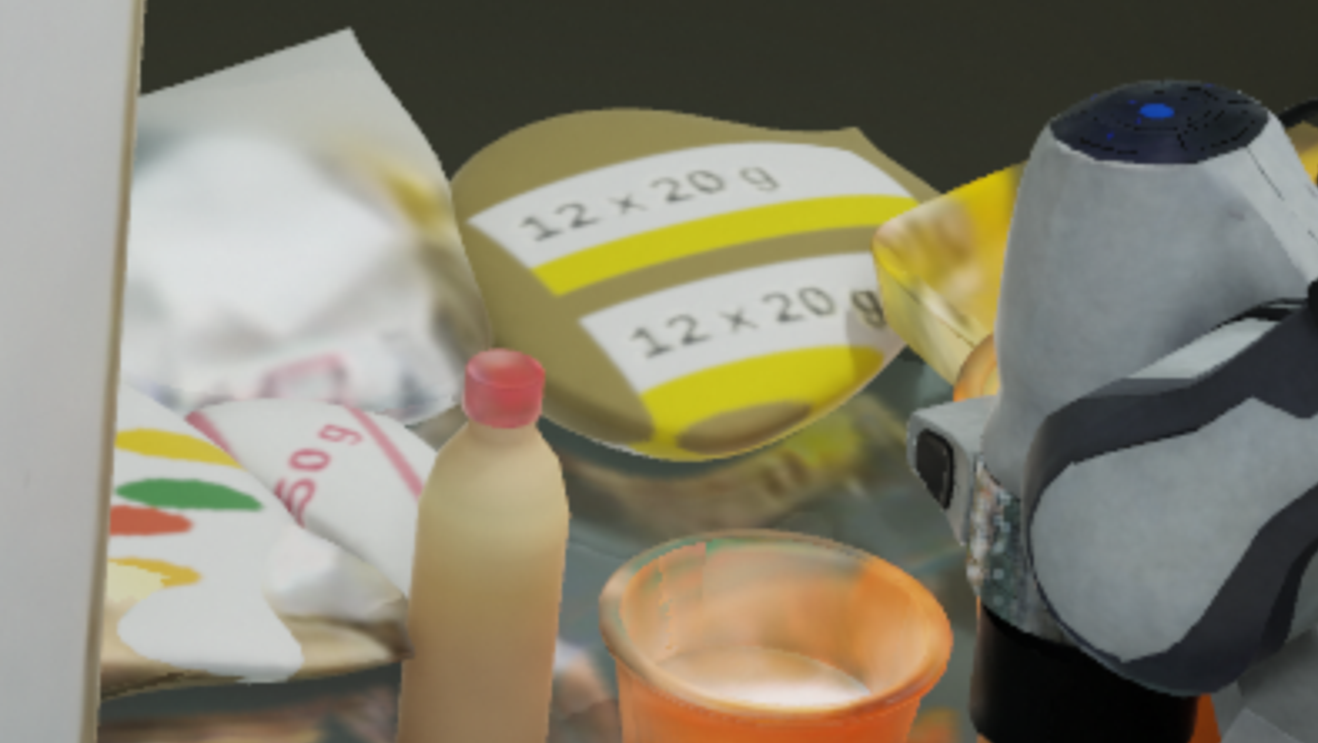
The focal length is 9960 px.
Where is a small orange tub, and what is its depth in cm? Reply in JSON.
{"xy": [771, 640], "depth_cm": 364.1}
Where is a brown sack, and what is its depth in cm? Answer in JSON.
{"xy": [332, 594], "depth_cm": 358.8}
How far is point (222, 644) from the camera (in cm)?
353.7
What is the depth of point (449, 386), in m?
3.715
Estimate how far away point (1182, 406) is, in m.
3.028
